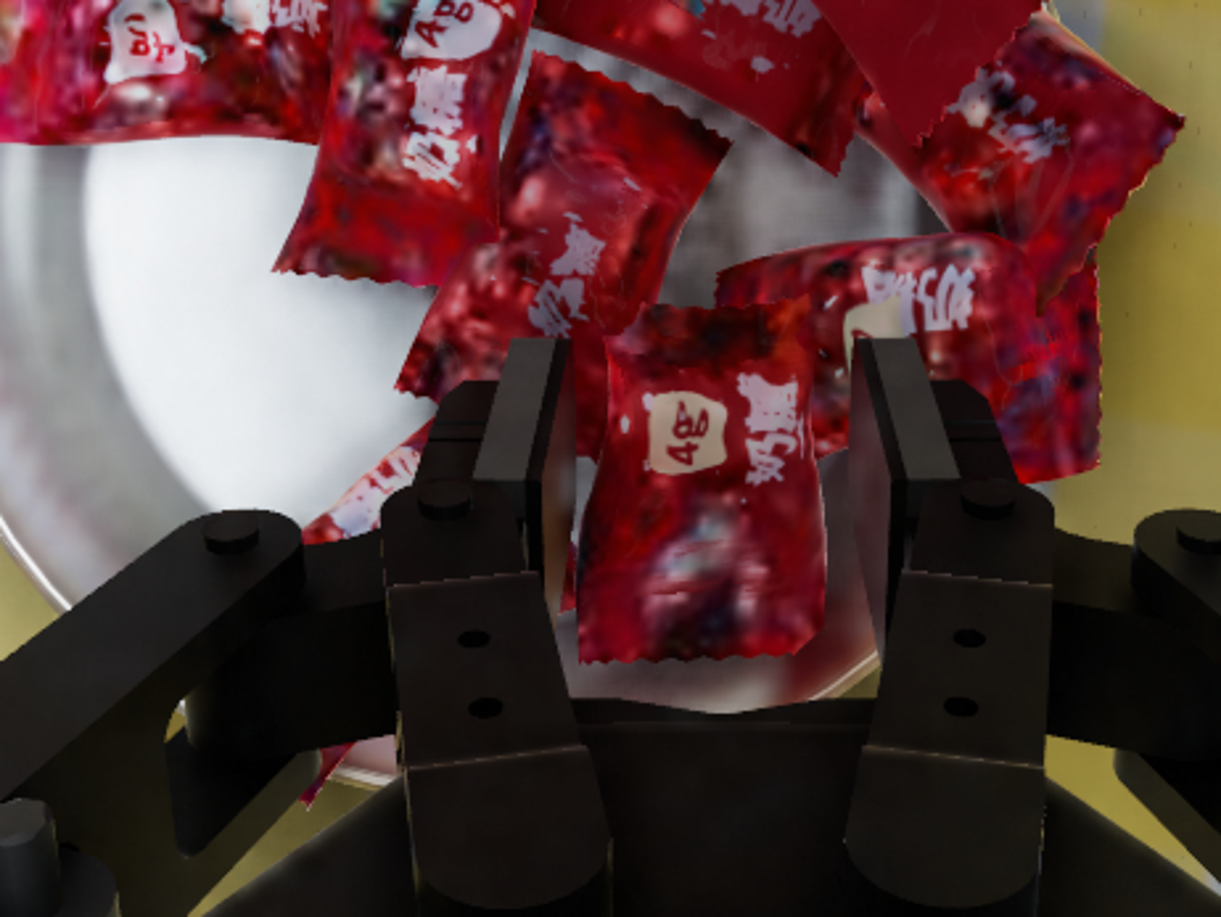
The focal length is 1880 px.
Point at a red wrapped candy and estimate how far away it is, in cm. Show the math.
Position in the image: (672, 495)
Edges: (687, 307), (704, 654)
Span in pixels = sqrt((704 - 687)**2 + (654 - 307)**2) = 347 px
Physical span ~ 4.1 cm
Distance = focal length * physical span / span in pixels = 1880 * 4.1 / 347 = 22.2 cm
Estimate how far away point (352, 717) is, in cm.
16.8
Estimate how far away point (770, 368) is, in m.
0.221
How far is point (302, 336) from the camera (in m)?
0.228
